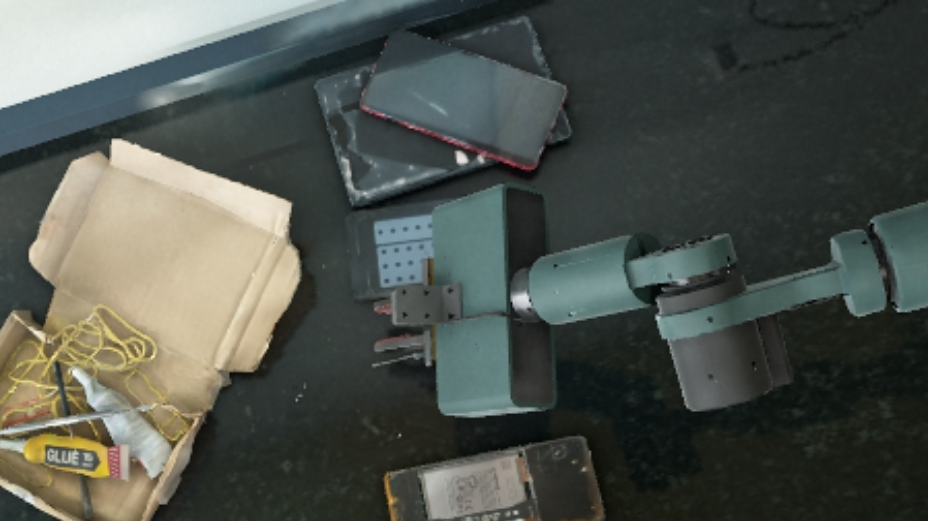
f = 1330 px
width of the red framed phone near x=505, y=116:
3.0 inches
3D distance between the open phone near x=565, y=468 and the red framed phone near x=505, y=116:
11.3 inches
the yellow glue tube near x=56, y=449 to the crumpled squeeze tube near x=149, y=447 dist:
2.8 inches
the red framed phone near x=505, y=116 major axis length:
6.1 inches
